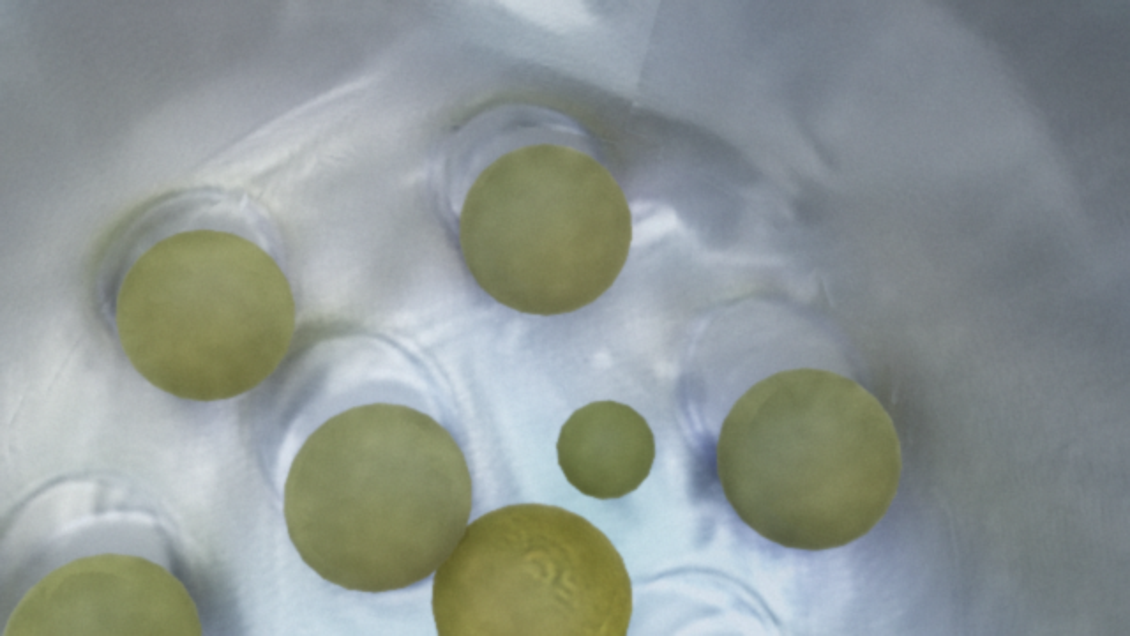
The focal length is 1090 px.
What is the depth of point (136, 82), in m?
0.192
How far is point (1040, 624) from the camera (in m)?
0.198
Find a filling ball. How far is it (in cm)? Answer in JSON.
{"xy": [604, 458], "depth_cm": 20.9}
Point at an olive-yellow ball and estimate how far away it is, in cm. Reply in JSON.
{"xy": [177, 299], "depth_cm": 20.2}
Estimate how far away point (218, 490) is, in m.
0.227
